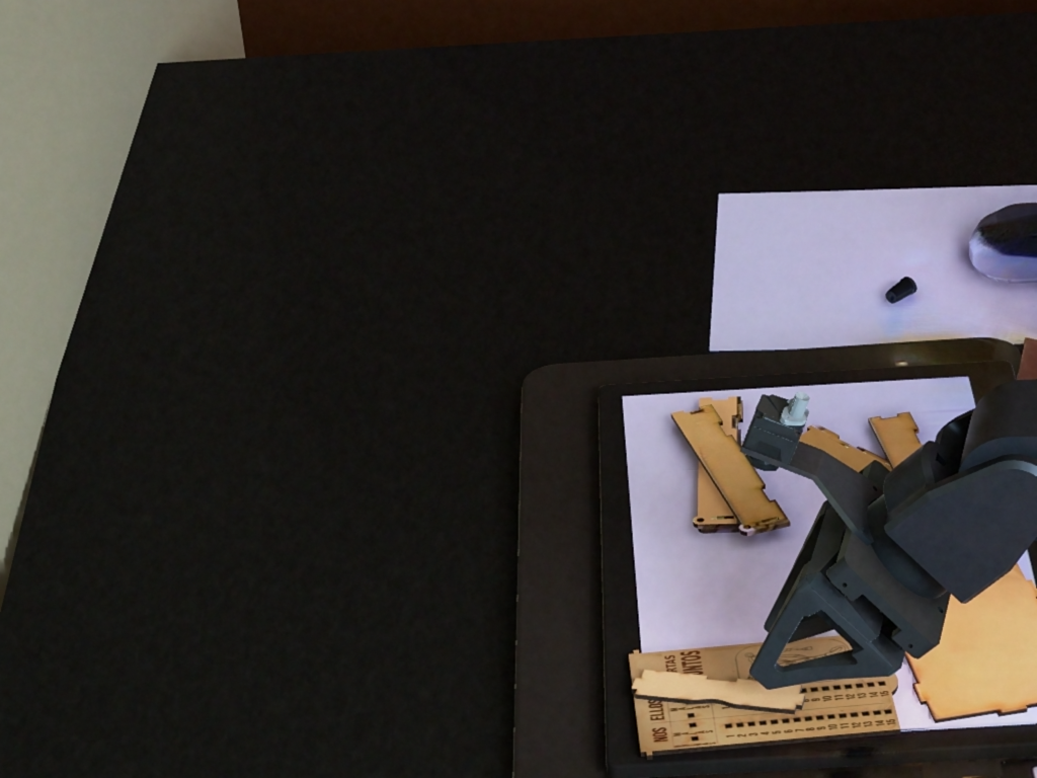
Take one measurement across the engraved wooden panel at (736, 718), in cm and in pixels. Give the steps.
Physical size ≈ 13.2 cm
Edge pixels: (638, 726), (895, 707)
Size in the image = √((895 − 638)² + (726 − 707)²) = 258 px
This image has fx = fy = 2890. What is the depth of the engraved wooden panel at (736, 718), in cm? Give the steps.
Depth = focal length × physical size ÷ size in the image = 2890 × 13.2 ÷ 258 = 147.9 cm
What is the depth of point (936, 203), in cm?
199.9
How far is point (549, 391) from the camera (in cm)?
179.9
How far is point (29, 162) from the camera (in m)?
1.855
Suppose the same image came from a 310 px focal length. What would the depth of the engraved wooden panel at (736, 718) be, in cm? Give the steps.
Depth = focal length × physical size ÷ size in the image = 310 × 13.2 ÷ 258 = 15.9 cm
